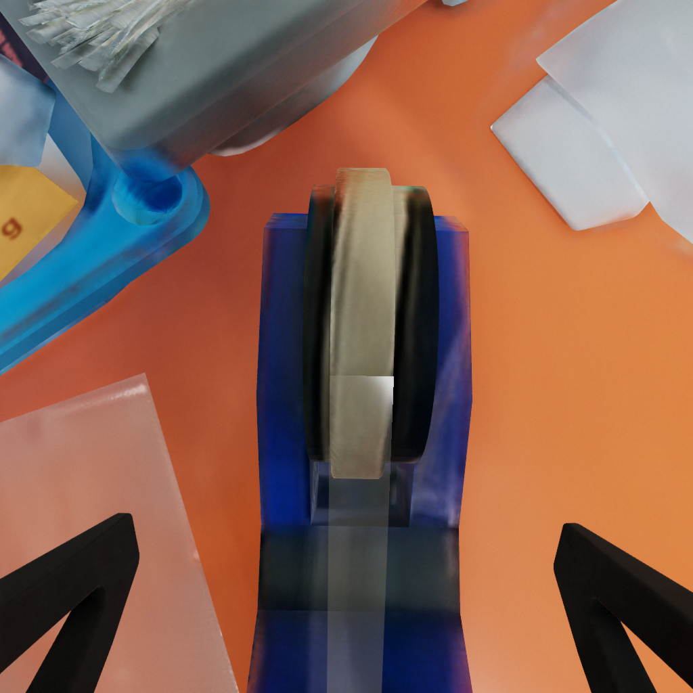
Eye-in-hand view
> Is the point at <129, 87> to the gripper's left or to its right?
Left
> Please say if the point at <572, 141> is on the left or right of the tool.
Right
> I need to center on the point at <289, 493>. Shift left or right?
Left
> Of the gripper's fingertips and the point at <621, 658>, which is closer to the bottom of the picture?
The point at <621, 658>
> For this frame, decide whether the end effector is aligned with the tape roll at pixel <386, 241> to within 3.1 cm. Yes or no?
No
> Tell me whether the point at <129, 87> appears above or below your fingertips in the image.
Above
